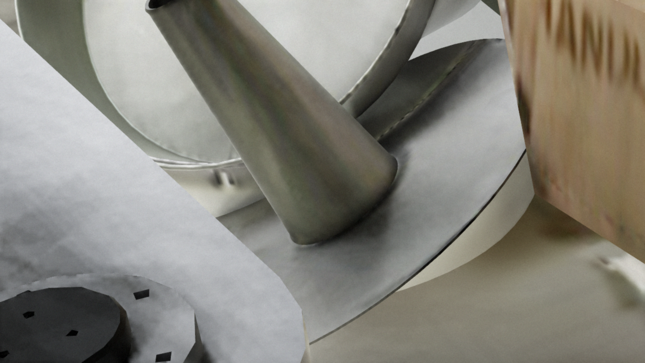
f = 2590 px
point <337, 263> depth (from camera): 40.9 inches.
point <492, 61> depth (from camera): 43.2 inches.
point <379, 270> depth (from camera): 39.8 inches.
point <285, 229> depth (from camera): 43.1 inches.
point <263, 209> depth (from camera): 44.4 inches.
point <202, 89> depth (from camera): 41.2 inches.
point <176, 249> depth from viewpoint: 30.2 inches.
